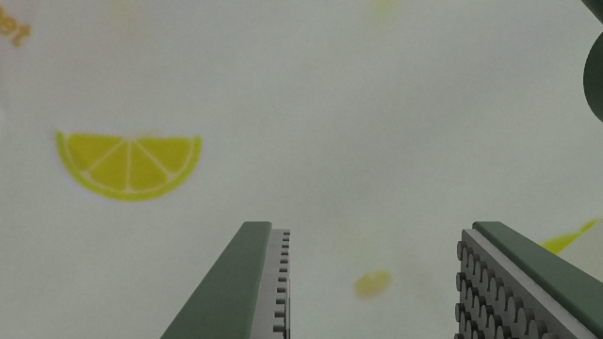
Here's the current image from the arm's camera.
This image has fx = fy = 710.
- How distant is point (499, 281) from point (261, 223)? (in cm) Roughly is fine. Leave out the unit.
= 4
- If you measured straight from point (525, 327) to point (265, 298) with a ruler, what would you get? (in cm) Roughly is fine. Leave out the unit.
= 3
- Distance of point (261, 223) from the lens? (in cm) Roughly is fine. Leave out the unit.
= 11
